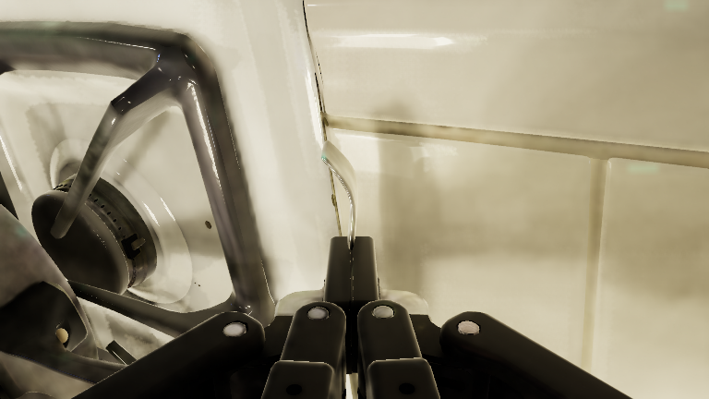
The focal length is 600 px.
Counting only the direction the gripper points, the burner grate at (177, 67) is ahead of the jaw tips by 40 millimetres.
To point straight at the burner grate, the robot's hand shifts in its camera picture up.
To center on the burner grate, the arm must translate left.
